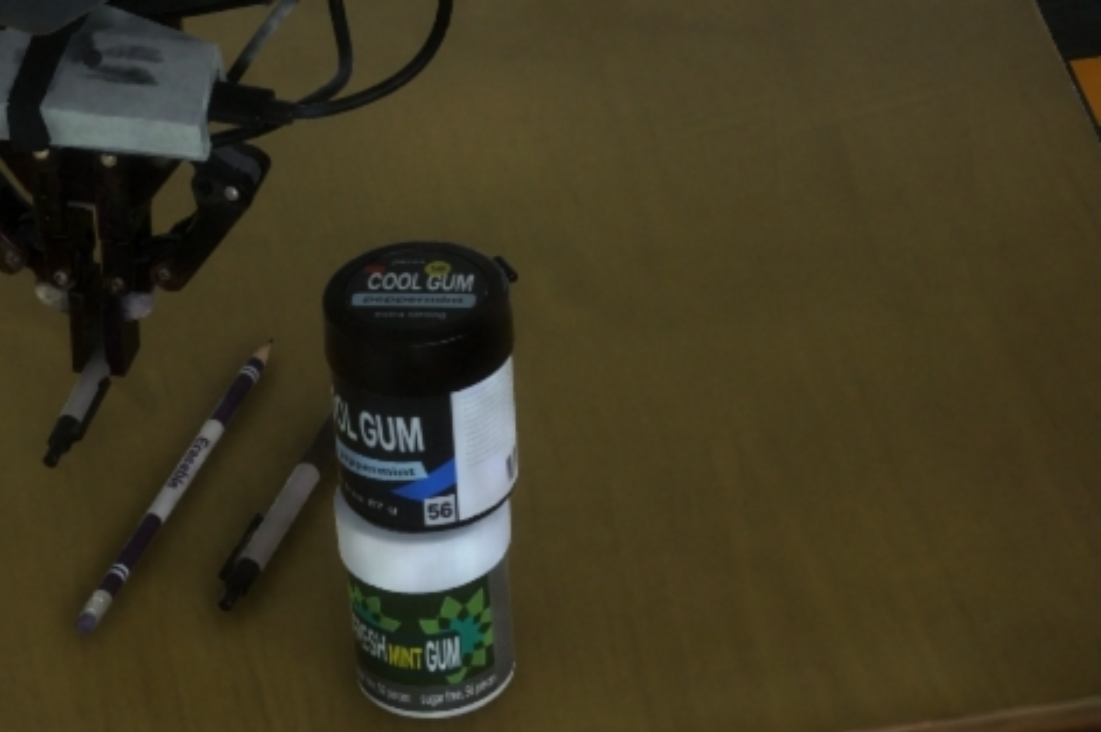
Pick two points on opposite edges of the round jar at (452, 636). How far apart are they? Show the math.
Actual span ~ 5.6 cm
Edges: (354, 645), (512, 631)
Apparent span = sqrt((512 - 354)**2 + (645 - 631)**2) = 159 px
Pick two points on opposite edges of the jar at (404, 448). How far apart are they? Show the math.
Actual span ~ 6.2 cm
Edges: (336, 453), (515, 442)
Apparent span = sqrt((515 - 336)**2 + (453 - 442)**2) = 179 px
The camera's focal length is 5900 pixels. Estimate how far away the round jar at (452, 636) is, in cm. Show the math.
Depth = focal length * actual span / apparent span = 5900 * 5.6 / 159 = 207.8 cm
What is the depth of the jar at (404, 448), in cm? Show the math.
Depth = focal length * actual span / apparent span = 5900 * 6.2 / 179 = 204.4 cm
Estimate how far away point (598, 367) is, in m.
2.24
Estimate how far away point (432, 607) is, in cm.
203.7
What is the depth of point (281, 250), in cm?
231.6
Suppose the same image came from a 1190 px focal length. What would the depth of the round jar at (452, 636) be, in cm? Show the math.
Depth = focal length * actual span / apparent span = 1190 * 5.6 / 159 = 41.9 cm
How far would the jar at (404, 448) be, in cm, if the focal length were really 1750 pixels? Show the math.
Depth = focal length * actual span / apparent span = 1750 * 6.2 / 179 = 60.6 cm
